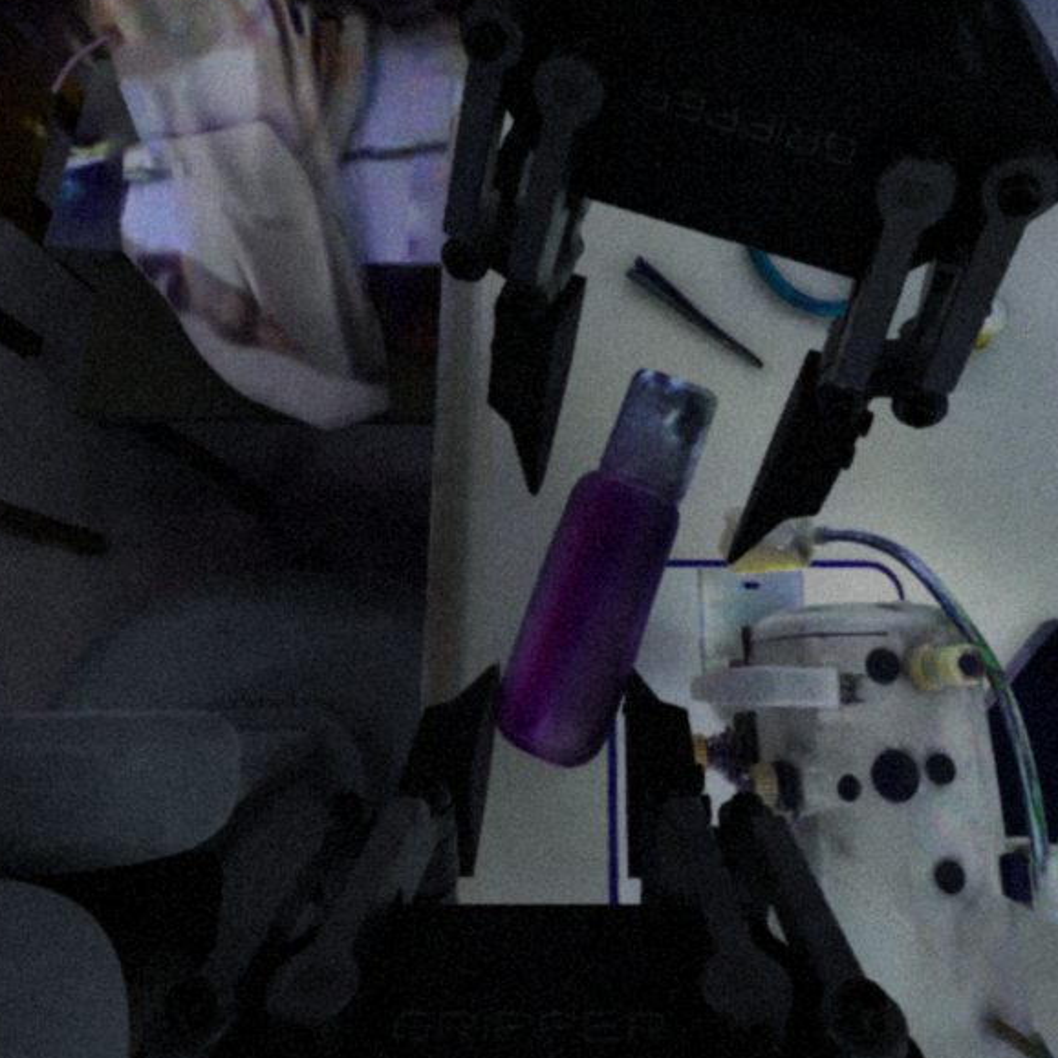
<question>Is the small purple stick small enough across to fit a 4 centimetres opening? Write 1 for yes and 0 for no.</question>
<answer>1</answer>
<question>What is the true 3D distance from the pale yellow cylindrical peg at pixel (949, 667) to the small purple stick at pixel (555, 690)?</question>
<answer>16.0 centimetres</answer>
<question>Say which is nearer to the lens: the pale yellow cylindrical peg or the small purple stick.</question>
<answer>the small purple stick</answer>
